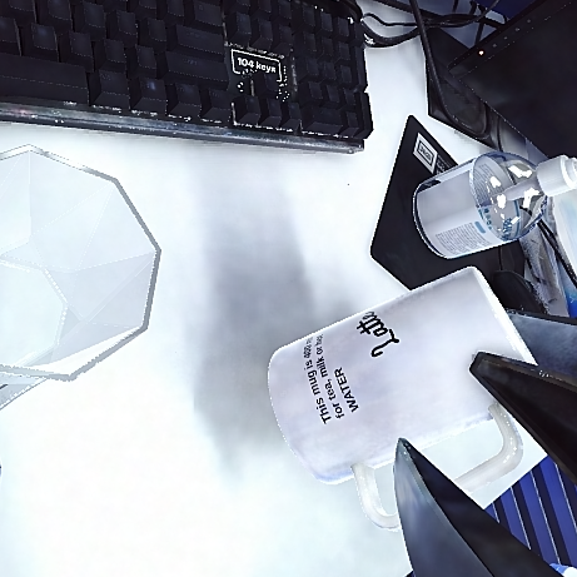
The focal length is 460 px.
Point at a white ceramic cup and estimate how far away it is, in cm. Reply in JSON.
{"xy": [352, 392], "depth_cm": 22.9}
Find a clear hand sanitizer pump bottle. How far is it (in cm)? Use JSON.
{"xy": [478, 192], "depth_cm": 40.6}
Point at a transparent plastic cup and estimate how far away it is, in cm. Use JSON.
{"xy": [64, 280], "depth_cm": 24.6}
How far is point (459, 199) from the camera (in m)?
0.420
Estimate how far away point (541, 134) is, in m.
0.617
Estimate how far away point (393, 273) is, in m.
0.424
